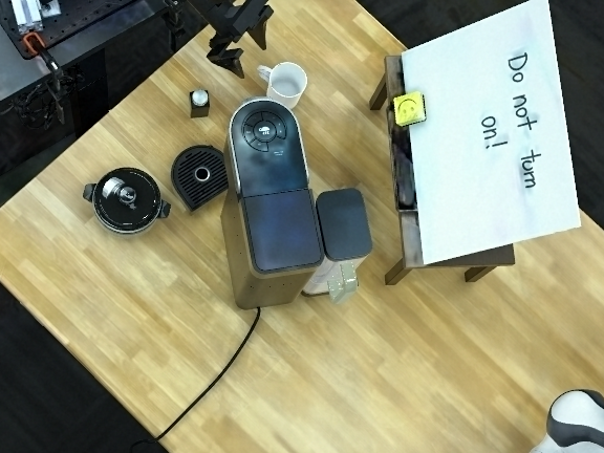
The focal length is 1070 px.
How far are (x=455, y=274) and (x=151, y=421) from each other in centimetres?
64.4

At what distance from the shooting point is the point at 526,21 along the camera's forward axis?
70.33 inches

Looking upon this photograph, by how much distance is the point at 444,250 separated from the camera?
6.007ft

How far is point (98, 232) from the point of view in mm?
1994

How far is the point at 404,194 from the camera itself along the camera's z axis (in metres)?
1.886

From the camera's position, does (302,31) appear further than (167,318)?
Yes

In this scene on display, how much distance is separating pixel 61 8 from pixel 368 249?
0.770 meters

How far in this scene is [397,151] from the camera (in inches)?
75.05

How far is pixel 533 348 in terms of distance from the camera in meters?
2.062

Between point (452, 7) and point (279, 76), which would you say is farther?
point (452, 7)

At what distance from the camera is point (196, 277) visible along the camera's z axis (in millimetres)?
1999

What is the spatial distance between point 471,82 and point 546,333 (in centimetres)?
54.1

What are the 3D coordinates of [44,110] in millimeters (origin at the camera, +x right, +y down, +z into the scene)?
(-506, -228, 2089)

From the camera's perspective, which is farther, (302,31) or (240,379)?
(302,31)

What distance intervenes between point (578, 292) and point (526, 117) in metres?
0.493

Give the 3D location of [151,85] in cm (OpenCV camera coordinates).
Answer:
(-29.5, -27.6, 208.7)

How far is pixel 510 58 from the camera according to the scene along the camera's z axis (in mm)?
1798

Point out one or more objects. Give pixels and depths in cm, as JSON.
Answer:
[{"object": "white board", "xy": [498, 64], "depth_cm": 181.1}, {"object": "dark brown small table", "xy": [483, 262], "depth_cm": 188.2}, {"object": "white cup", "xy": [289, 82], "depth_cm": 211.7}, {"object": "black coffee maker", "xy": [255, 205], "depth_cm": 173.2}, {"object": "dark brown stand", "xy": [404, 185], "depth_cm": 189.1}, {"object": "black pot lid", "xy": [135, 197], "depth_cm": 194.6}]
